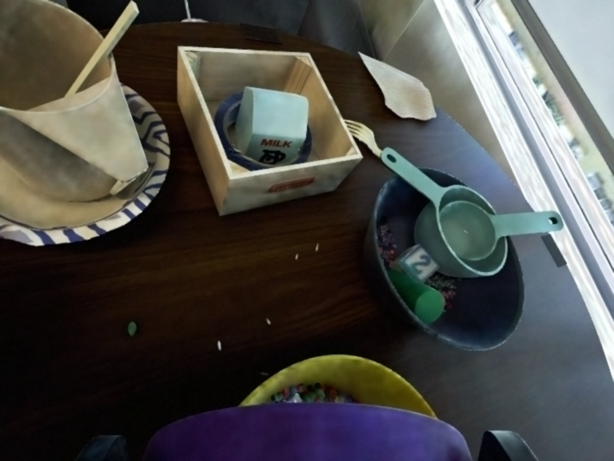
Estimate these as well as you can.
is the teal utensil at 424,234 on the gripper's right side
Yes
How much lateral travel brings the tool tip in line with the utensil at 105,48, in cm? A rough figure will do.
Left by 11 centimetres
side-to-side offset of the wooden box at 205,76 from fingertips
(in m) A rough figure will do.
Left by 0.10 metres
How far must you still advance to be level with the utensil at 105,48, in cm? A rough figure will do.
~13 centimetres
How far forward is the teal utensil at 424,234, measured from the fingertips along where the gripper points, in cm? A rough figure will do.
~21 centimetres
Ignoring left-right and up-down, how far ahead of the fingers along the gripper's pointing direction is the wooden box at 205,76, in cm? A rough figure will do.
~25 centimetres
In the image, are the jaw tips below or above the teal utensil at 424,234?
Below
